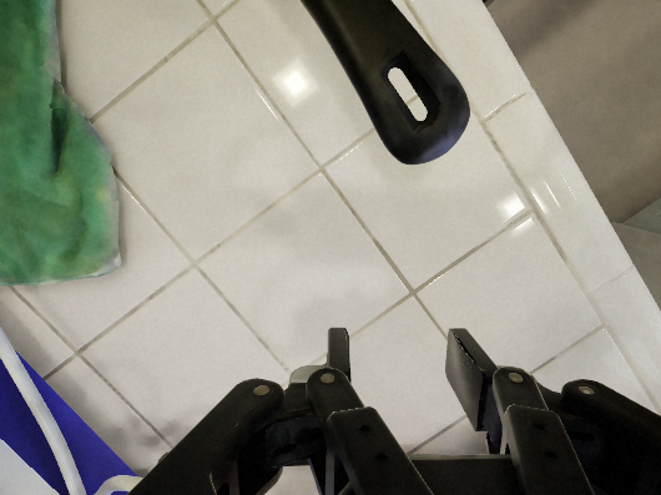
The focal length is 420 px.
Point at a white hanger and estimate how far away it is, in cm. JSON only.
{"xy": [49, 422], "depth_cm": 23.4}
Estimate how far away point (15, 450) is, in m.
0.24
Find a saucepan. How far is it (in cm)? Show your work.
Pixel: (382, 46)
Edges: (353, 86), (426, 43)
Size in pixels = sqrt((426 - 353)^2 + (86 - 43)^2) = 85 px
Real size: about 3.2 cm
Depth = focal length * real size / size in pixels = 420 * 3.2 / 85 = 15.8 cm
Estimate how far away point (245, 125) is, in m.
0.27
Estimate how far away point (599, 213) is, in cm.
29.7
